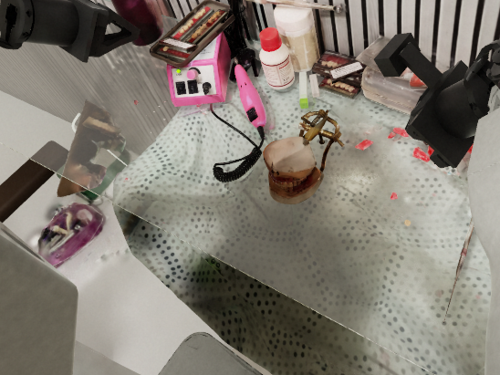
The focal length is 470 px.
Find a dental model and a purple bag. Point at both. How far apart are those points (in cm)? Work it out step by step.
Dental model: pixel (297, 166), depth ≈ 57.7 cm
Purple bag: pixel (79, 229), depth ≈ 152.2 cm
Offset across the image ≈ 75.3 cm
Depth offset = 152.2 − 57.7 = 94.5 cm
Straight-line distance = √(offset across the image² + depth offset²) = √(75.3² + 94.5²) = 120.8 cm
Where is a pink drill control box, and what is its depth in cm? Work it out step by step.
Pixel: (196, 78)
Opposite edges: (167, 74), (229, 65)
Apparent span = √((229 − 167)² + (74 − 65)²) = 63 px
True span ≈ 10.4 cm
Distance from the camera = focal length × true span / apparent span = 470 × 10.4 / 63 = 77.6 cm
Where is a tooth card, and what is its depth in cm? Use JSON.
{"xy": [211, 23], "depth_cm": 78.3}
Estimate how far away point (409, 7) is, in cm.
63.5
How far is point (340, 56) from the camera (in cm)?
76.1
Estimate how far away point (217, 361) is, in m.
1.058
